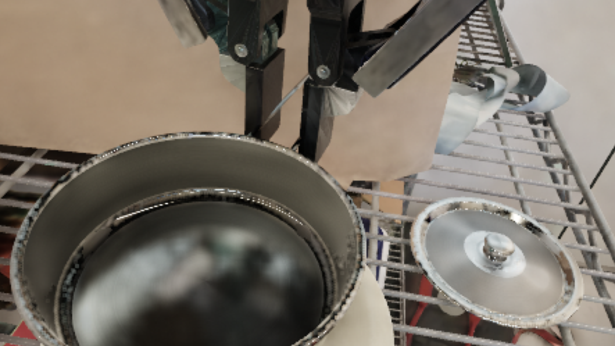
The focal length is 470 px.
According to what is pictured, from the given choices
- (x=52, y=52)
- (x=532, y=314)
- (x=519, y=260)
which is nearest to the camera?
(x=532, y=314)

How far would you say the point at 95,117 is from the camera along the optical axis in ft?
1.016

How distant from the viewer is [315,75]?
0.160 metres

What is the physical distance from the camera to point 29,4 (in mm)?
296

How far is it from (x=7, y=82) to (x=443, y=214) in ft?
0.959

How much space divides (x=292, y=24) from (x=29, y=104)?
0.584ft

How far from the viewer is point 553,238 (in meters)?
0.284

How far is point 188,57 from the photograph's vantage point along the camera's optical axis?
31.1 centimetres

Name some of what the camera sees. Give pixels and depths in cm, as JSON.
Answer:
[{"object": "round metal container", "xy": [253, 248], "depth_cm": 16.8}, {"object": "silver lid", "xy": [486, 261], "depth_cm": 26.3}, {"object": "light blue crumpled sheet", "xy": [454, 132], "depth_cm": 33.4}]

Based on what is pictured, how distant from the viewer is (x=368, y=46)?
6.03 inches

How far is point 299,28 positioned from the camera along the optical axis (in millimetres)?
299

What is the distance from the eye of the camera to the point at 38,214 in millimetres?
135

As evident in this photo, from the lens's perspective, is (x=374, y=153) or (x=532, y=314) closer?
(x=532, y=314)

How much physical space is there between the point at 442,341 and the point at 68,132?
2.834ft

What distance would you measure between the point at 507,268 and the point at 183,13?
0.214m

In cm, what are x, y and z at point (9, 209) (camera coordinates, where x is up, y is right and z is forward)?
(-7.5, -62.1, 98.1)

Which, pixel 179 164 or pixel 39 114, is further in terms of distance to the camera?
pixel 39 114

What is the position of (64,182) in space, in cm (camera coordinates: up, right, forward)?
(-0.3, -7.5, 14.6)
